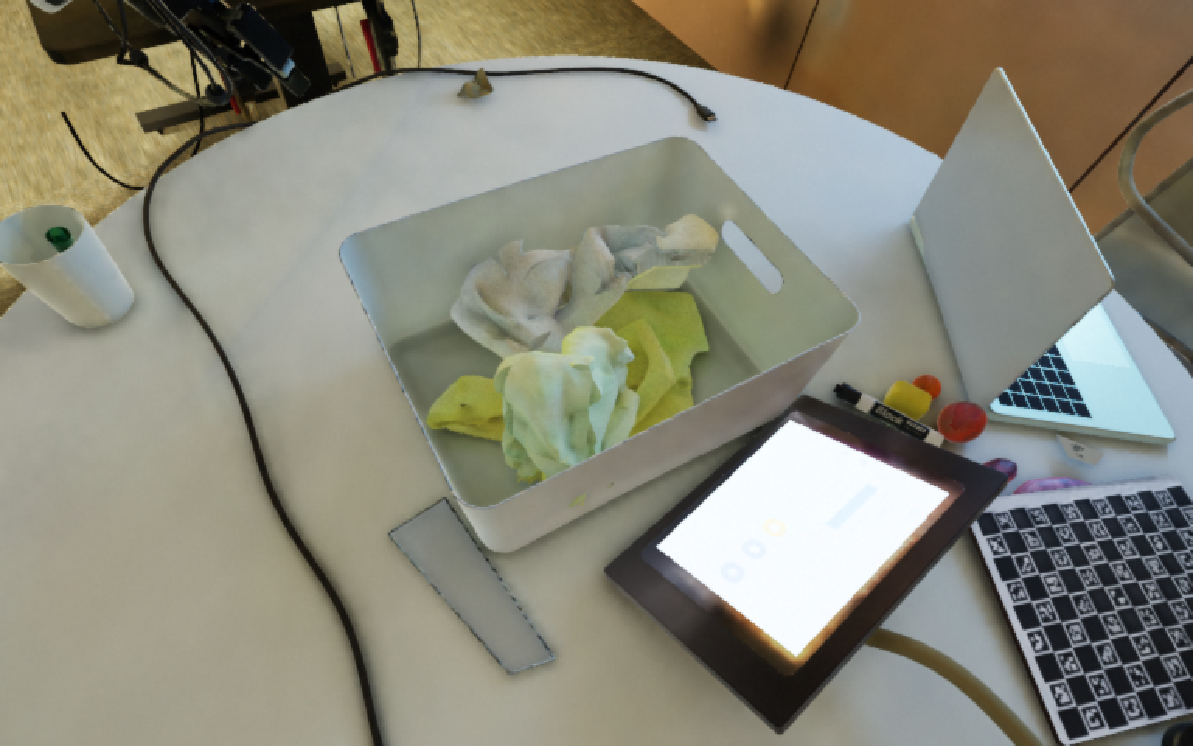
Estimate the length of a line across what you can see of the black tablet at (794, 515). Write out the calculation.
Physical size ≈ 20.1 cm
Edge pixels: (730, 457), (896, 608)
Size in pixels = √((896 − 730)² + (608 − 457)²) = 224 px
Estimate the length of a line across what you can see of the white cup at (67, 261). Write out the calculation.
Physical size ≈ 8.3 cm
Edge pixels: (38, 297), (93, 230)
Size in pixels = √((93 − 38)² + (297 − 230)²) = 87 px
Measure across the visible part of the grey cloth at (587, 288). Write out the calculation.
Physical size ≈ 26.9 cm
Edge pixels: (450, 312), (689, 271)
Size in pixels = √((689 − 450)² + (312 − 271)²) = 242 px
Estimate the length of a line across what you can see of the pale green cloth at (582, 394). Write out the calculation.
Physical size ≈ 12.1 cm
Edge pixels: (505, 428), (625, 376)
Size in pixels = √((625 − 505)² + (428 − 376)²) = 131 px
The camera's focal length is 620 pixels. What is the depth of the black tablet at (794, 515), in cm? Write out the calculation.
Depth = focal length × physical size ÷ size in pixels = 620 × 20.1 ÷ 224 = 55.6 cm
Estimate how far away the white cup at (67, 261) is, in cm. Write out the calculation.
Depth = focal length × physical size ÷ size in pixels = 620 × 8.3 ÷ 87 = 59.1 cm
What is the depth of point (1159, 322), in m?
1.15
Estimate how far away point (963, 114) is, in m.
1.66
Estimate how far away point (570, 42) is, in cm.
233.3
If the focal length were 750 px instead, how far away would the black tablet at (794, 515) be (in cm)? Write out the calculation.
Depth = focal length × physical size ÷ size in pixels = 750 × 20.1 ÷ 224 = 67.3 cm
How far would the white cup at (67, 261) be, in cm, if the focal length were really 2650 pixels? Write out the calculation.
Depth = focal length × physical size ÷ size in pixels = 2650 × 8.3 ÷ 87 = 252.8 cm
